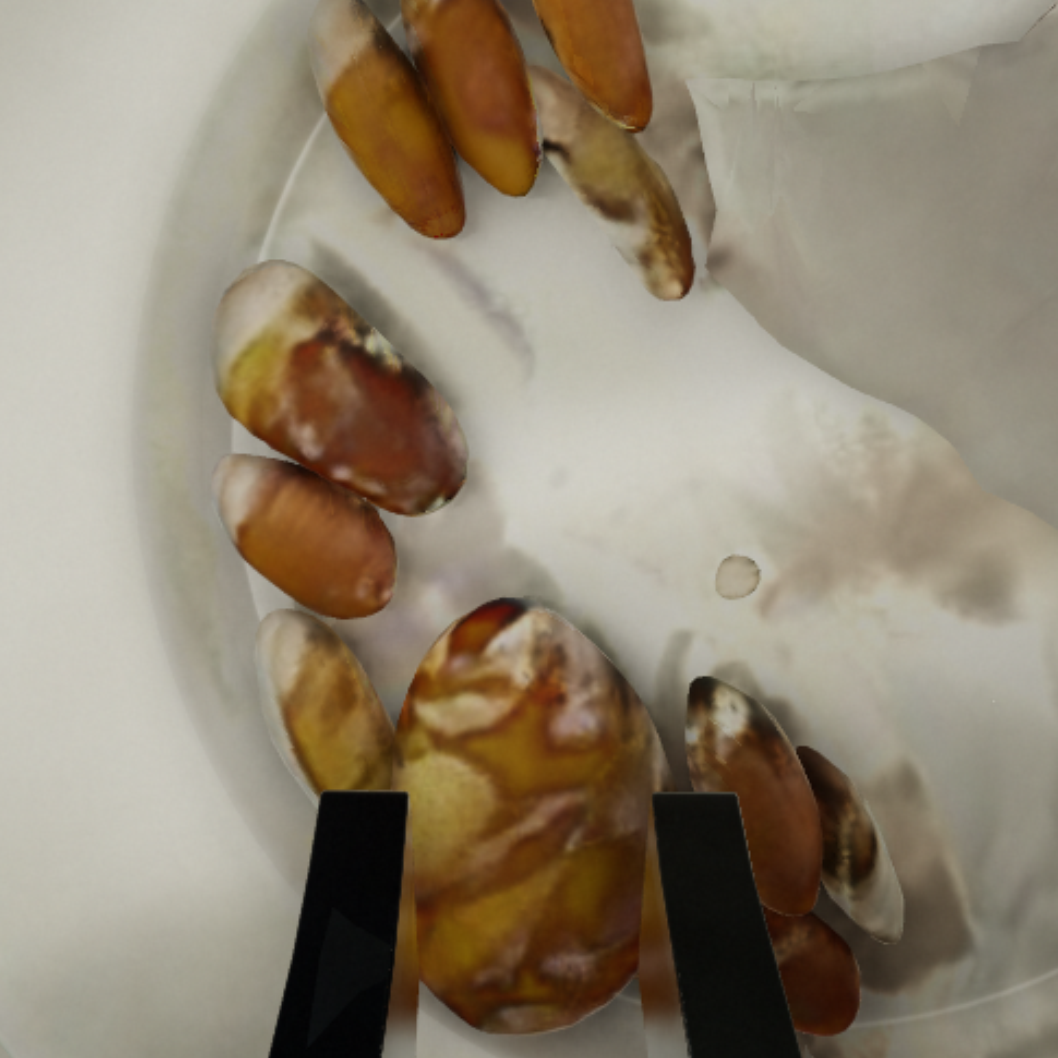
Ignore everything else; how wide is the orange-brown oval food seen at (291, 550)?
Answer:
0.5 inches
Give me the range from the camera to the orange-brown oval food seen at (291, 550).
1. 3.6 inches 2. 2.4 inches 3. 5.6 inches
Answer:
3. 5.6 inches
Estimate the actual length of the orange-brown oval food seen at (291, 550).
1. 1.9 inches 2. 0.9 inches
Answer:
2. 0.9 inches
